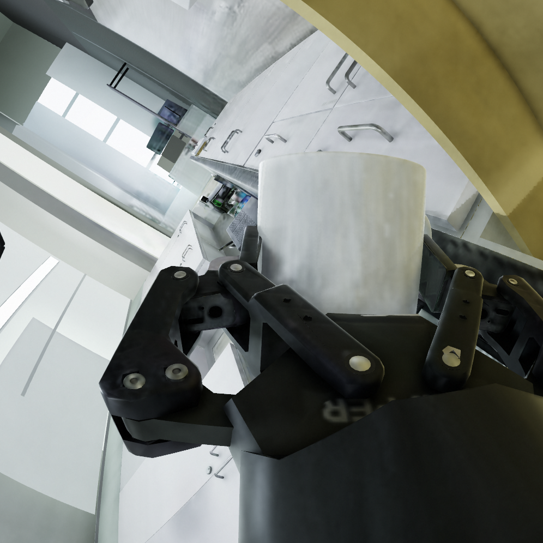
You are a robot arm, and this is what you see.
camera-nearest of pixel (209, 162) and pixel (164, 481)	pixel (164, 481)
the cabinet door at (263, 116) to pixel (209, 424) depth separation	1048 millimetres
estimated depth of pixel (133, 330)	87 millimetres
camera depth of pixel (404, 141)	348 millimetres
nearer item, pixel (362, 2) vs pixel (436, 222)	pixel (362, 2)
